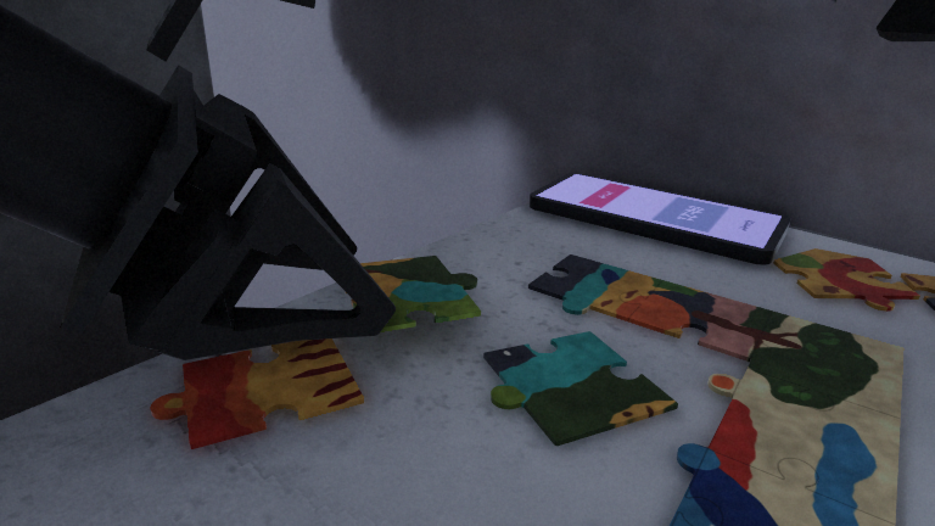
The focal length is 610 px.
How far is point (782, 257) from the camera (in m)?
0.376
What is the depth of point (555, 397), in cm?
23.8
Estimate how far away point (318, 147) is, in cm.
76.1
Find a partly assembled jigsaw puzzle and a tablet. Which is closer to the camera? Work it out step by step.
Partly assembled jigsaw puzzle: pixel (740, 323), depth ≈ 29.5 cm
Tablet: pixel (750, 244), depth ≈ 36.8 cm
Depths: 29.5 < 36.8
Closer to the camera: partly assembled jigsaw puzzle
